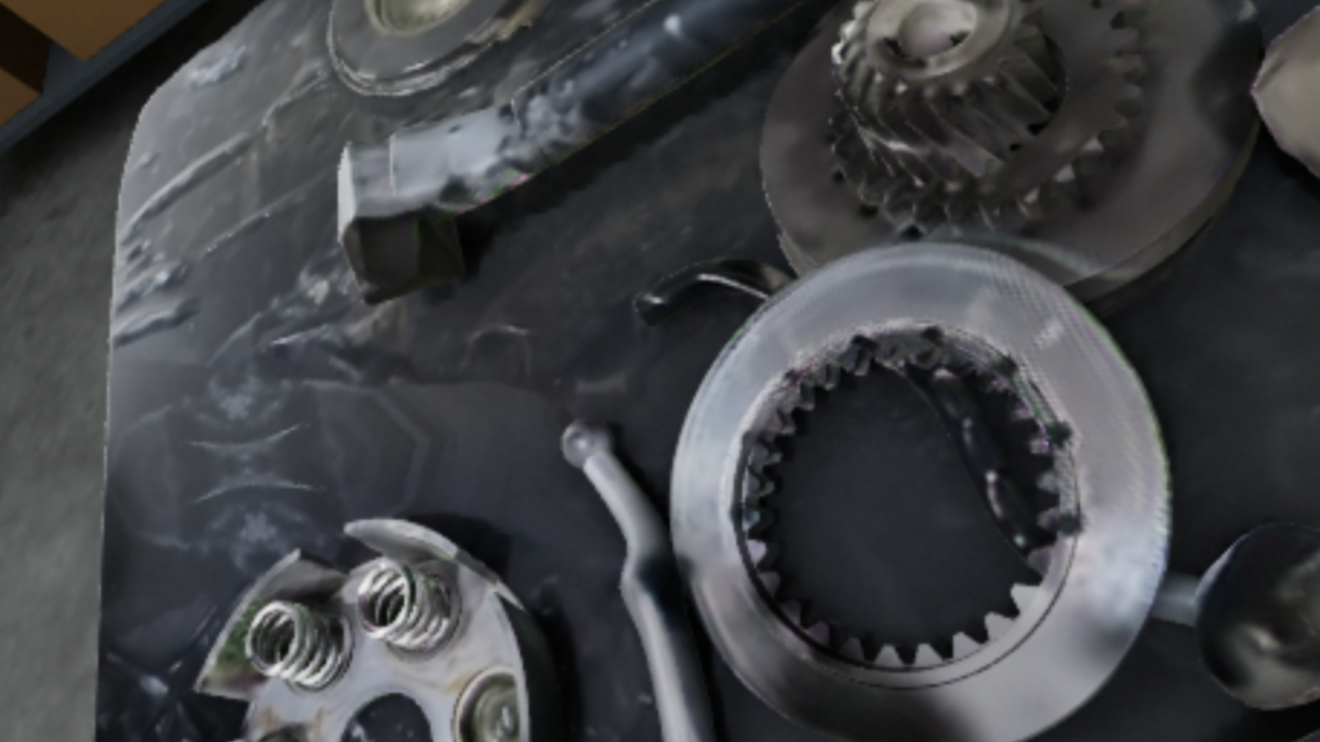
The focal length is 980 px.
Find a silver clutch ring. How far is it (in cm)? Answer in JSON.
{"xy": [1090, 581], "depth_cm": 16.5}
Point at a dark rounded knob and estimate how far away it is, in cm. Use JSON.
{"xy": [1249, 619], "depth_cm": 15.6}
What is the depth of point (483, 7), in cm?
33.7
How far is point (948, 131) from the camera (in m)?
0.184
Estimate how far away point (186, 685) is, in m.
0.292
